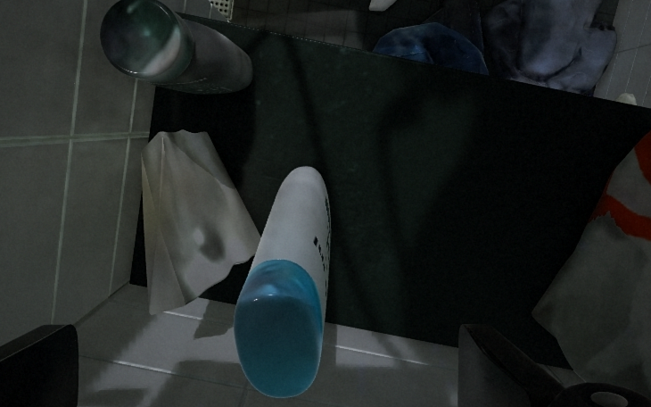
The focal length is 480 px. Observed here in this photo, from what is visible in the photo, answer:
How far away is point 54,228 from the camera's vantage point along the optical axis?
0.25m

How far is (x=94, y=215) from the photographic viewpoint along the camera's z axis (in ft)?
0.96

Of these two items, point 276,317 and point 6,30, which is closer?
point 276,317

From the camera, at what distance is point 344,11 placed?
3.975 ft

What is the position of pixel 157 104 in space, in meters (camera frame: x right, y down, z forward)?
(-0.124, -0.073, 0.350)

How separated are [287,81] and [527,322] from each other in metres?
0.26

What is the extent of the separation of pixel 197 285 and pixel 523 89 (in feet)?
0.86

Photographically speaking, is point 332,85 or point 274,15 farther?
point 274,15

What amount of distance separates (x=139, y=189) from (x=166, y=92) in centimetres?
7.6

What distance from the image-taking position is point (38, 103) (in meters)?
0.21

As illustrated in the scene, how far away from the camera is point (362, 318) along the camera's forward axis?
1.235ft

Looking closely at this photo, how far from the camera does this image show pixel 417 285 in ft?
1.22

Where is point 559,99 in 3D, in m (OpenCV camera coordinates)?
(0.170, -0.075, 0.348)

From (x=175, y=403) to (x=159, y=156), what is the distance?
12.8cm

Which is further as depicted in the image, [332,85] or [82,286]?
[332,85]

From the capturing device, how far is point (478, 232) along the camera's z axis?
364mm

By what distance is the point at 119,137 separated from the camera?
12.13 inches
